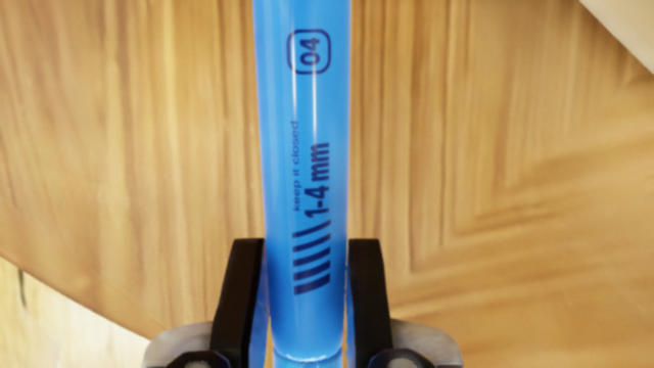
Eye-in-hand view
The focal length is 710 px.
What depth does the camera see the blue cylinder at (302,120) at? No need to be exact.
13 centimeters, roughly.

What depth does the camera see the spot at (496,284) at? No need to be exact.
25 centimeters, roughly.

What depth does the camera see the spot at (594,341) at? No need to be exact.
26 centimeters, roughly.

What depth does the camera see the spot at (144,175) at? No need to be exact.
24 centimeters, roughly.

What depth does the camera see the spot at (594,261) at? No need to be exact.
25 centimeters, roughly.

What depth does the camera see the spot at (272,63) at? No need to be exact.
13 centimeters, roughly.

